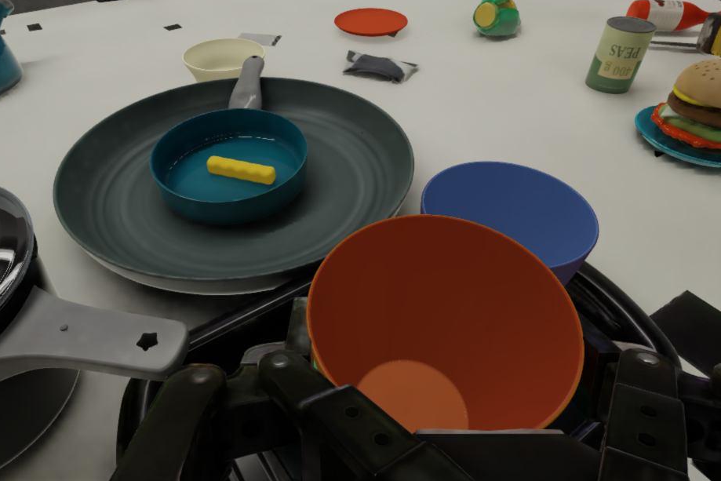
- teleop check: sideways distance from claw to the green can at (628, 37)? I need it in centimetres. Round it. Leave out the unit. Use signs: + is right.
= 25
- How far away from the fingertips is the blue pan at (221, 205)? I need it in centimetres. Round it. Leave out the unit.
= 18
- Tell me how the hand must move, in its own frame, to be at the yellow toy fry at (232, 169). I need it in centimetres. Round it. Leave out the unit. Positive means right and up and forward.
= -10, 2, 20
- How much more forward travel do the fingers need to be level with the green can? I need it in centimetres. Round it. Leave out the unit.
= 33
